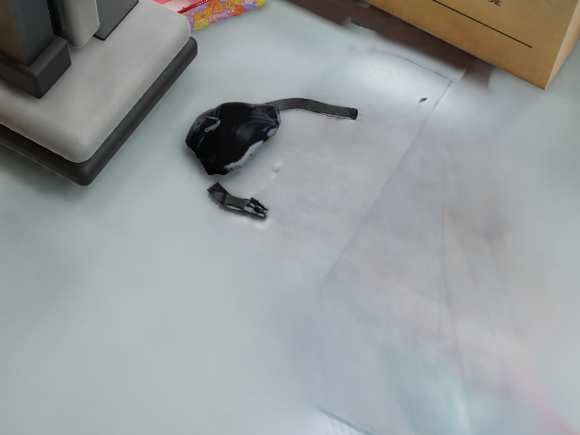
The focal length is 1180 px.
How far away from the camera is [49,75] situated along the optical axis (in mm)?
2653

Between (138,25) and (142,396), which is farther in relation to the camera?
(138,25)

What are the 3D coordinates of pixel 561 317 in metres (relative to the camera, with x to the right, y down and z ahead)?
(0.608, 0.224, 2.656)

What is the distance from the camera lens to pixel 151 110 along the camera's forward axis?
2.835 m

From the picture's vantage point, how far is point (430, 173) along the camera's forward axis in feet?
9.350

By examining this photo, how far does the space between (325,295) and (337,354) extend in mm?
148

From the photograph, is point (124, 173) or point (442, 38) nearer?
point (124, 173)

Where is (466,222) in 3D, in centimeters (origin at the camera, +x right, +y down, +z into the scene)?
(41.5, 1.2, 278.0)

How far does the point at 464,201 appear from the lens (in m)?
2.811

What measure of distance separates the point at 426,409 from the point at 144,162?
895 millimetres

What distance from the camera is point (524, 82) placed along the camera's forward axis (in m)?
3.010

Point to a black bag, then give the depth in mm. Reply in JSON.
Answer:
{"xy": [222, 141], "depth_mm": 2797}

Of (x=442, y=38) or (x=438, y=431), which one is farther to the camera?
(x=442, y=38)

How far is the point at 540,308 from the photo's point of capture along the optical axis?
2.667 metres

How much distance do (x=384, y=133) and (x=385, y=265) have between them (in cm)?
37.6

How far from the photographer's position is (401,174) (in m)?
2.845

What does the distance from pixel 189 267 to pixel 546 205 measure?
2.820 feet

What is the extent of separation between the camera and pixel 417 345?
2.607m
